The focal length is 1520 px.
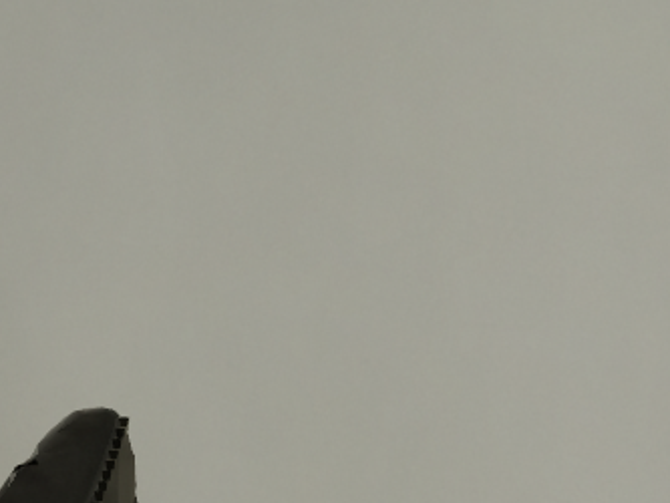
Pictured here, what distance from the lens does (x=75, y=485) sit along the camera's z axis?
95 millimetres

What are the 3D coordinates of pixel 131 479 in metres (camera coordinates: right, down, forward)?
(-0.014, 0.016, 0.106)

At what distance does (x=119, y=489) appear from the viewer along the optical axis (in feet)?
0.33

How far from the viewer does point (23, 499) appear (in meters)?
0.09

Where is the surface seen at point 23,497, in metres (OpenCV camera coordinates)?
(-0.019, 0.015, 0.094)

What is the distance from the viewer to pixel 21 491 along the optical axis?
94 mm

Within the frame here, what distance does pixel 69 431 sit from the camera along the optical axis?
0.10 meters

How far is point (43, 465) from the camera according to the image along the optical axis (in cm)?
9.7

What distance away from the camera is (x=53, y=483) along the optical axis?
0.312 ft

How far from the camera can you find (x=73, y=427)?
102 mm

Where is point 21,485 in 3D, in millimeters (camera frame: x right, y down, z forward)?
(-19, 14, 95)

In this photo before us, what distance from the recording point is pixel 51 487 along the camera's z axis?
0.311ft
